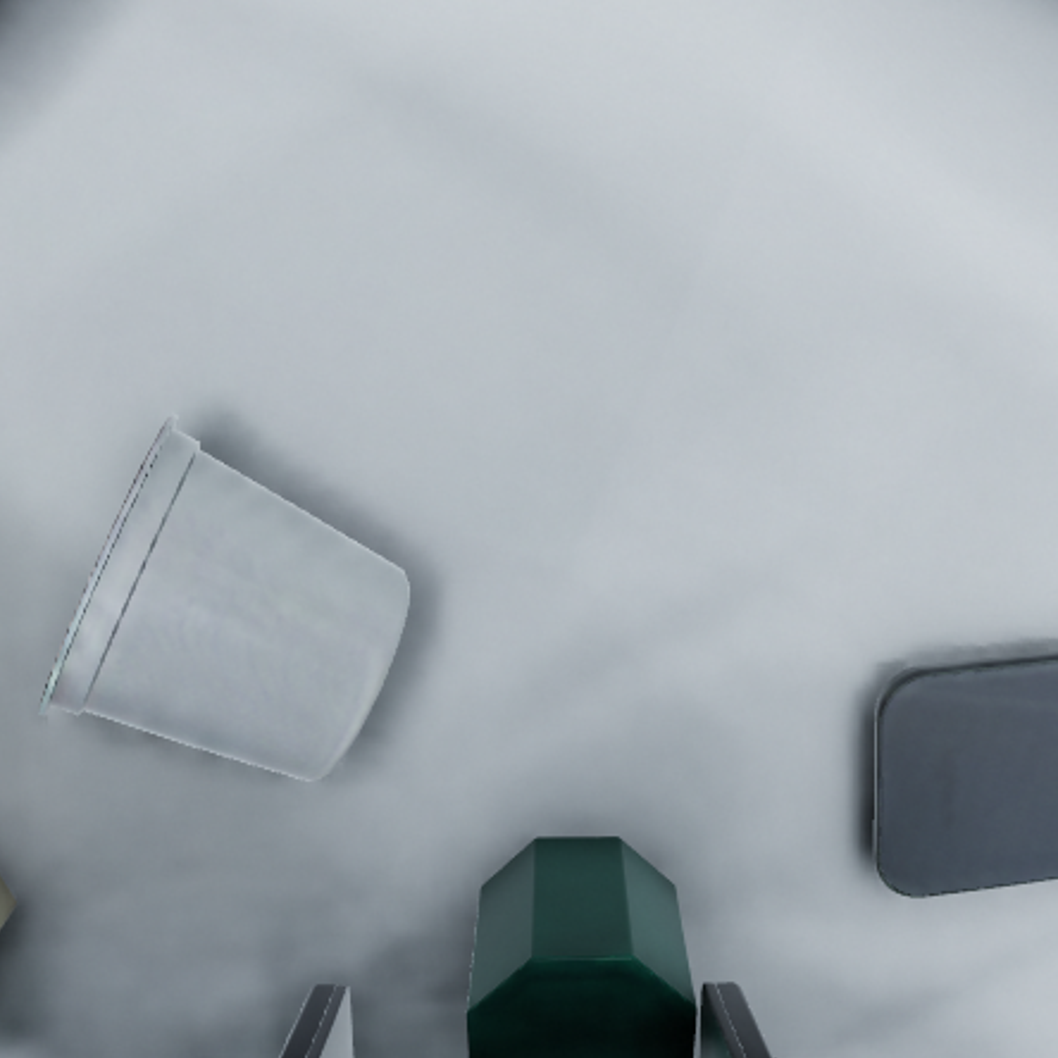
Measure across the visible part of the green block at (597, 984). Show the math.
Real span ≈ 3.7 cm
Edge pixels: (469, 984), (692, 984)
Span in the image = 692 - 469 = 223 px
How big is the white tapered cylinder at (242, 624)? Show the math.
Real span ≈ 4.4 cm
Edge pixels: (97, 560), (381, 686)
Span in the image = √((381 - 97)² + (686 - 560)²) = 311 px
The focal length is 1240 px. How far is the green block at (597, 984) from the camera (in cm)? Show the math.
Depth = focal length · real span / span in the image = 1240 · 3.7 / 223 = 20.6 cm
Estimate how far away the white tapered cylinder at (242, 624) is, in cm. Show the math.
Depth = focal length · real span / span in the image = 1240 · 4.4 / 311 = 17.5 cm
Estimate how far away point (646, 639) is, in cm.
21.2
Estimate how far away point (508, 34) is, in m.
0.176
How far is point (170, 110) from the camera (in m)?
0.180
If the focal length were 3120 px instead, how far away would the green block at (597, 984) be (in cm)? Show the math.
Depth = focal length · real span / span in the image = 3120 · 3.7 / 223 = 51.8 cm
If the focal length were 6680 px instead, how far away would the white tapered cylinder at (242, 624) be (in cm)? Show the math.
Depth = focal length · real span / span in the image = 6680 · 4.4 / 311 = 94.5 cm
